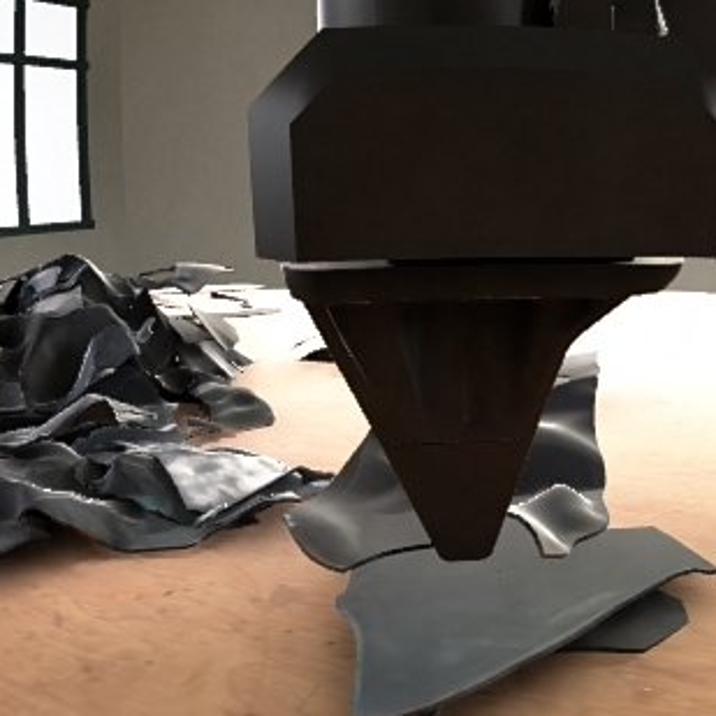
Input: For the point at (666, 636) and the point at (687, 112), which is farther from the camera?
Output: the point at (666, 636)
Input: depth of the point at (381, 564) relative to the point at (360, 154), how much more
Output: ~5 inches
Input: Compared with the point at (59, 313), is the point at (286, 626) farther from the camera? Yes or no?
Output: no
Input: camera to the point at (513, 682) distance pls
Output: ~6 inches
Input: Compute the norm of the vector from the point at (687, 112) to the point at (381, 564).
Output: ~6 inches
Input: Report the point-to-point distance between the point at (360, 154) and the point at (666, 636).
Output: ~5 inches
